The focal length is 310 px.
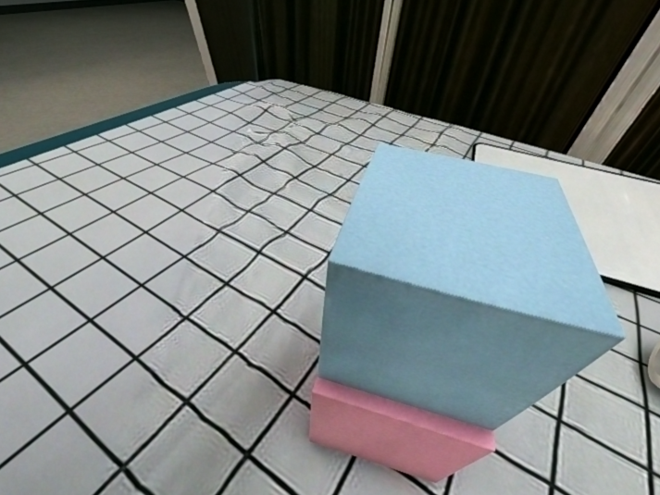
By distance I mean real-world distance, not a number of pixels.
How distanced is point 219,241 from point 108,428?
15.1 cm

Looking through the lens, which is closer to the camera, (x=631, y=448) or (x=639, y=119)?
(x=631, y=448)

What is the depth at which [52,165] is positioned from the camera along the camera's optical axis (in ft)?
1.140

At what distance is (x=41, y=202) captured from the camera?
302mm

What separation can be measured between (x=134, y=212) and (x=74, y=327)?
0.122 m

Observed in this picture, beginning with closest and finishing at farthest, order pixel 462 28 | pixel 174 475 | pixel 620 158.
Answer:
pixel 174 475, pixel 620 158, pixel 462 28

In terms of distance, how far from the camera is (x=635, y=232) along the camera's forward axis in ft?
1.049

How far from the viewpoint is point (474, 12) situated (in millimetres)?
632

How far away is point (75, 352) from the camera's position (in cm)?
20.1

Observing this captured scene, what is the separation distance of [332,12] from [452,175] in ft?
2.924

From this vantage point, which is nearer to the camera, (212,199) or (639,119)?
(212,199)

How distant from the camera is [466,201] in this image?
0.102m

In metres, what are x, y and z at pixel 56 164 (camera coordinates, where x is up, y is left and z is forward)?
(0.090, 0.296, 0.349)

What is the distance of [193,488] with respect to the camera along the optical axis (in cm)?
15.5

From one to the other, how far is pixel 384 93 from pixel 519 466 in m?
0.974

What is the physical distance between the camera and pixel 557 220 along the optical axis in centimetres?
9.8

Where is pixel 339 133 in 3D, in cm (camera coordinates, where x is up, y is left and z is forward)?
(16.2, -1.4, 45.0)
